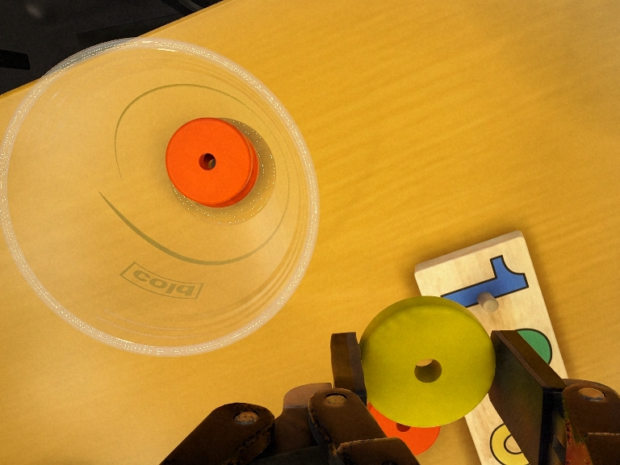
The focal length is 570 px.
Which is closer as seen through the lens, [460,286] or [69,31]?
[460,286]

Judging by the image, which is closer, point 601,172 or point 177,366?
point 601,172

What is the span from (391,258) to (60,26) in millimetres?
1197

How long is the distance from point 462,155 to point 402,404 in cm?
14.5

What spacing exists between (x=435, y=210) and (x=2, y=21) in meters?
1.276

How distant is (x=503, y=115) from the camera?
26.3 centimetres

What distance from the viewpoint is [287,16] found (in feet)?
0.845

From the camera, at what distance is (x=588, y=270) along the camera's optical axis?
0.907ft

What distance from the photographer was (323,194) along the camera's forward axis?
273 mm

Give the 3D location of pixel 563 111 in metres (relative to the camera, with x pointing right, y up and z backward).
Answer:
(0.117, 0.056, -0.262)

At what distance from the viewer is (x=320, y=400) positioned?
118mm

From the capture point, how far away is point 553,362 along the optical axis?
10.81 inches

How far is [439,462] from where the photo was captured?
300 mm

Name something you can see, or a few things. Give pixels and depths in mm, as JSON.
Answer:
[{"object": "yellow circle", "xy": [402, 322], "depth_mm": 152}, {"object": "orange circle", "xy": [192, 166], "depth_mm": 250}]

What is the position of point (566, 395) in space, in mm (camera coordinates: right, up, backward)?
(53, -34, -119)

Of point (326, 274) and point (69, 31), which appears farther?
point (69, 31)

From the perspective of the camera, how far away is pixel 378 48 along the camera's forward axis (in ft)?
0.850

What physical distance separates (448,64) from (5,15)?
1264mm
